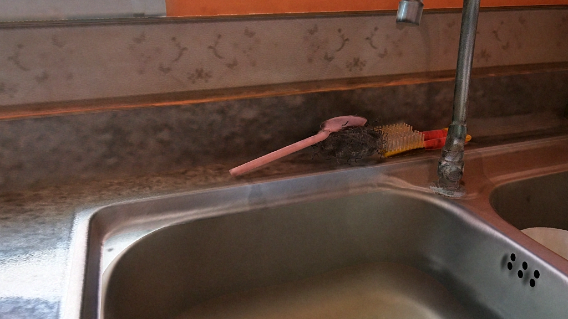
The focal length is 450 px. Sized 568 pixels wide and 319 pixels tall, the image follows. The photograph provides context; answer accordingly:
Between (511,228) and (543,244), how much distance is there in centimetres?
13.9

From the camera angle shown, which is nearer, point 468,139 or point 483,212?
point 483,212

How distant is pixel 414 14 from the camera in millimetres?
391

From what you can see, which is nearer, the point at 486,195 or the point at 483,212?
the point at 483,212

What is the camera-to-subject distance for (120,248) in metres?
0.466

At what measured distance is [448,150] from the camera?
1.832 feet

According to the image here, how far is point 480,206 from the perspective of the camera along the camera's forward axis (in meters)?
0.547

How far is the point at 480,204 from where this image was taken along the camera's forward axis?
1.807ft

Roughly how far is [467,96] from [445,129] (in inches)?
5.95

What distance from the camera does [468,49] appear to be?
1.747 ft

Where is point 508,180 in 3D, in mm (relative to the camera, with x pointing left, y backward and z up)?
(-306, -614, -29)

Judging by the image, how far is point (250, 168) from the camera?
563mm

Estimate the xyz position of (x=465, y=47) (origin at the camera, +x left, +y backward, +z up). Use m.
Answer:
(-0.215, -0.533, 0.132)

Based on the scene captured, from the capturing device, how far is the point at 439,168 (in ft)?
1.878

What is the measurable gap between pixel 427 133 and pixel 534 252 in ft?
0.863

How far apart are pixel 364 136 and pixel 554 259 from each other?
0.820ft

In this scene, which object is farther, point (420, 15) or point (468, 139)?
point (468, 139)
